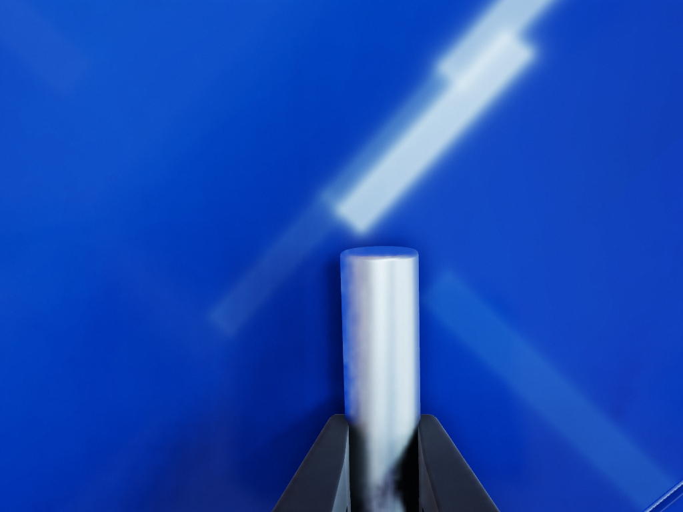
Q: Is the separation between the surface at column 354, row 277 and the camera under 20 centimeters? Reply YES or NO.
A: YES
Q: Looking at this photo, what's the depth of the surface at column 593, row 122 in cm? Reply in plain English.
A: Around 11.1 centimeters.
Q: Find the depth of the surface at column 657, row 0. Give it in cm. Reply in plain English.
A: It's about 10.8 centimeters away.
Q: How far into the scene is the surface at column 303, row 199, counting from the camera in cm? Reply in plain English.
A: About 11.6 centimeters.
